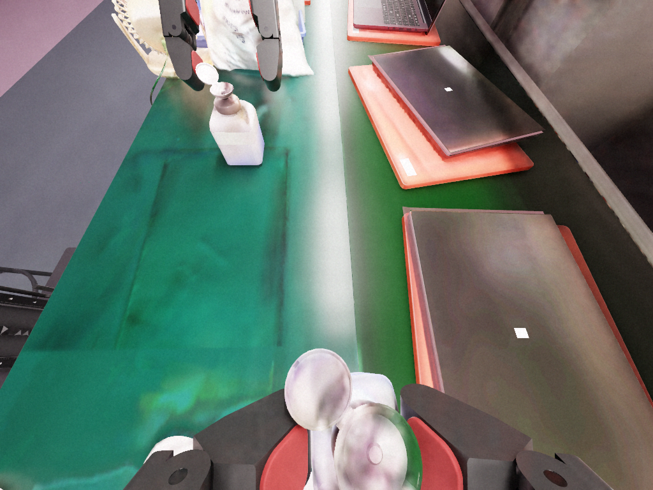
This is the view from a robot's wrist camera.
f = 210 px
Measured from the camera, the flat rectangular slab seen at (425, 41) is 60.2 cm away.
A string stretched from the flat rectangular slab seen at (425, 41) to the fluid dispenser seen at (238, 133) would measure 64.9 cm.
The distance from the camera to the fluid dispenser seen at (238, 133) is 32.7 cm.
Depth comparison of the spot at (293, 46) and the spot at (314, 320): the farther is the spot at (293, 46).
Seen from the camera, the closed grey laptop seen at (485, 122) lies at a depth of 41.7 cm.
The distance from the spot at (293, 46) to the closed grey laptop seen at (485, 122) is 44.5 cm.
